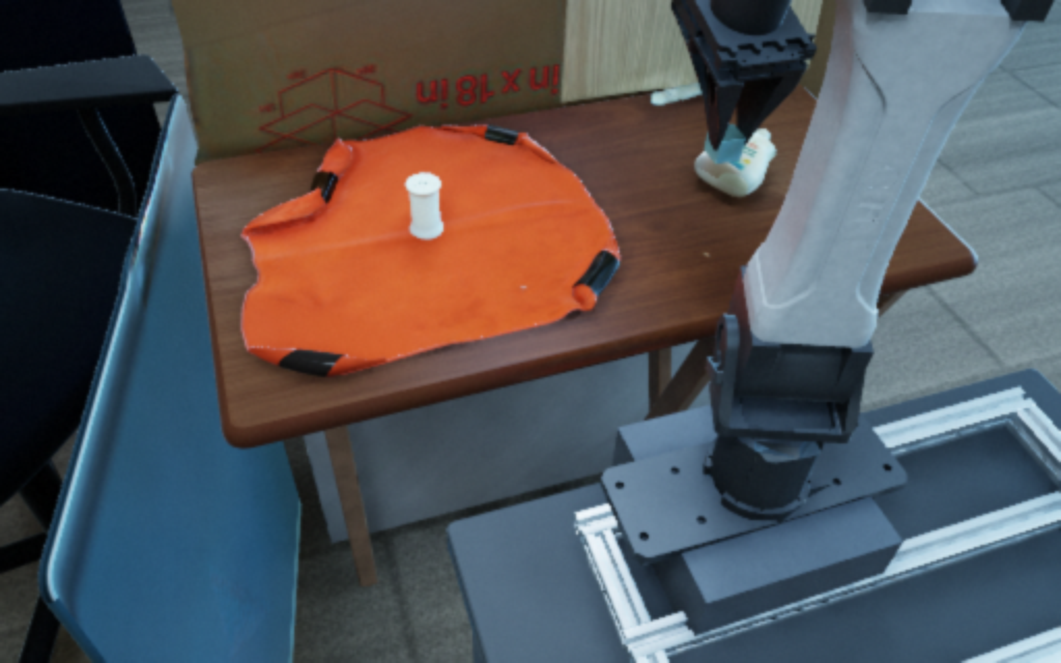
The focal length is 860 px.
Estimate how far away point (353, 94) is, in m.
0.826
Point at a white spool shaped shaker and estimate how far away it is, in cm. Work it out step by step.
Pixel: (427, 195)
Opposite edges: (423, 174), (426, 237)
Size in pixels = √((426 − 423)² + (237 − 174)²) = 63 px
True size ≈ 5.4 cm
Depth = focal length × true size ÷ size in pixels = 860 × 5.4 ÷ 63 = 73.7 cm
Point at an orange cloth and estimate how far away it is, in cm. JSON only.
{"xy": [342, 318], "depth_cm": 66.6}
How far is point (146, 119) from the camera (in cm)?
138.1
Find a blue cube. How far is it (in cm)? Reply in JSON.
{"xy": [728, 146], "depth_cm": 70.8}
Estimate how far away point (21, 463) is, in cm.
83.8
